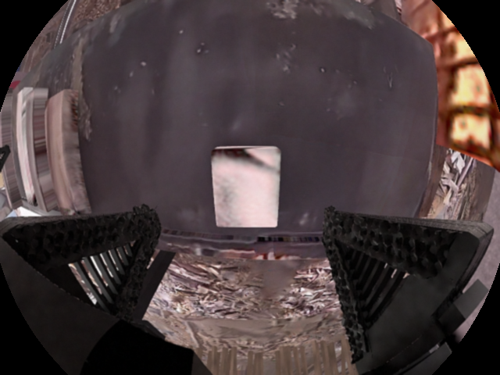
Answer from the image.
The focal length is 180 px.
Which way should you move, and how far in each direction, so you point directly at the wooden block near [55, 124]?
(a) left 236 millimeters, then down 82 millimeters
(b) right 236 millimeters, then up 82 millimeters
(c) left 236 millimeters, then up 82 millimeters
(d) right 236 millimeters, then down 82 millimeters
(c) left 236 millimeters, then up 82 millimeters
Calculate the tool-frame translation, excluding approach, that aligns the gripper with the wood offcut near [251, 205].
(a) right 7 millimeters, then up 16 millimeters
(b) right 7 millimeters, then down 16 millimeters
(b) right 7 millimeters, then down 16 millimeters
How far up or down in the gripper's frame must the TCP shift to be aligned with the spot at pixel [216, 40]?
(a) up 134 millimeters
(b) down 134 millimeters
(a) up 134 millimeters
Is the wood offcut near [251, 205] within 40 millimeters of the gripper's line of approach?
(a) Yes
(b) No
(a) Yes
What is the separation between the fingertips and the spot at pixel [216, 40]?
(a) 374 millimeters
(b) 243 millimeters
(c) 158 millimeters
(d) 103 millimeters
(c) 158 millimeters
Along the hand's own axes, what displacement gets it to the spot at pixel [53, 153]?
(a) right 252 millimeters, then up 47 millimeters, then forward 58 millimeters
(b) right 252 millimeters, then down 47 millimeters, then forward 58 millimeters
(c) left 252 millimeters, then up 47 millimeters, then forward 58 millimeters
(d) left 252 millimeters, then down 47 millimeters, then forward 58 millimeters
(c) left 252 millimeters, then up 47 millimeters, then forward 58 millimeters
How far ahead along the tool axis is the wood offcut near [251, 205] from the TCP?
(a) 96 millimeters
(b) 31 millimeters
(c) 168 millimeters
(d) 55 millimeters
(d) 55 millimeters
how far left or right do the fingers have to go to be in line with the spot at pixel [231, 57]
Left 10 millimeters.
